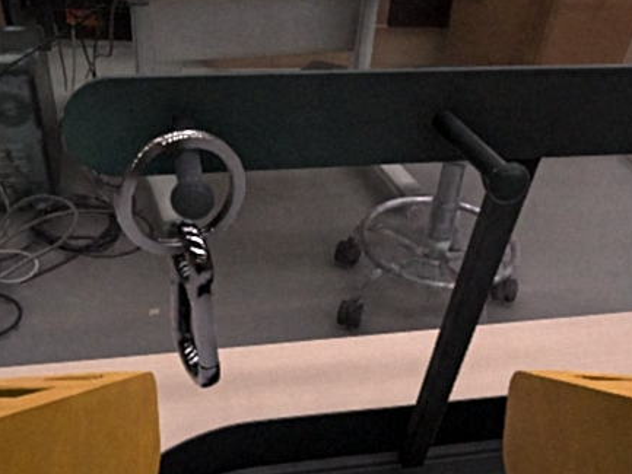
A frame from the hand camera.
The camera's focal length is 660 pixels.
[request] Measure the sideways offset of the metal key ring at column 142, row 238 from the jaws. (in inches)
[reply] 1.5 in left, more or less.
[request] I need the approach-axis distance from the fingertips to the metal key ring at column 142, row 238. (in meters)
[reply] 0.061 m along the approach axis.
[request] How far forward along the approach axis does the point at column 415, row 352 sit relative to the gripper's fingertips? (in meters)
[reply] 0.283 m or so.
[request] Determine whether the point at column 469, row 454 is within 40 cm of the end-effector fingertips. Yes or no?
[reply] Yes
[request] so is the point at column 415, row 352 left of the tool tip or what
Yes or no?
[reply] No
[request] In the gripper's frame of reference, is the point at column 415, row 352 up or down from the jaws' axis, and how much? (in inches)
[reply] The gripper should go 4.8 in down.
